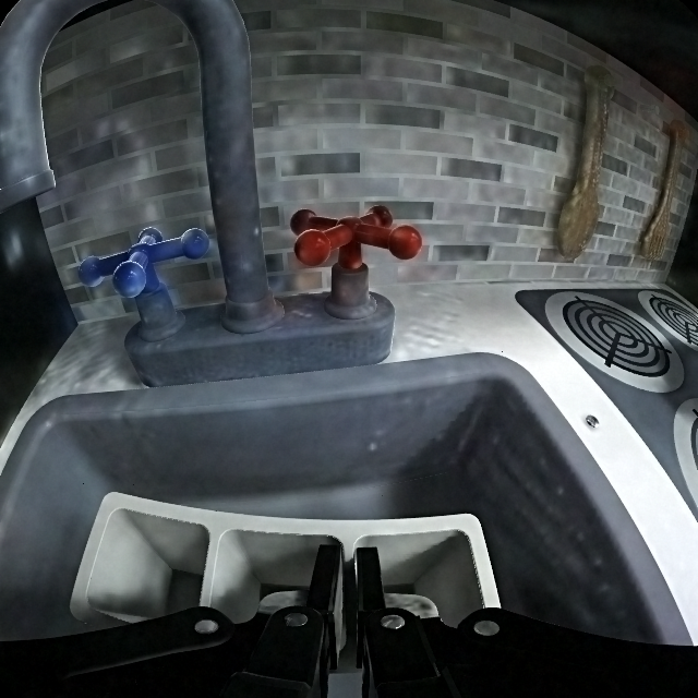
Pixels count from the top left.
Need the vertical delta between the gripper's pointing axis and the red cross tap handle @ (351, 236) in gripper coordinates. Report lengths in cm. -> up: 12.0
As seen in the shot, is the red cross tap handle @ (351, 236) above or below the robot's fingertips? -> above
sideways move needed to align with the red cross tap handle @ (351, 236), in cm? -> right: 0.2
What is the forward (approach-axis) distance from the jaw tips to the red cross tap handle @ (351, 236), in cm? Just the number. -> 1.3
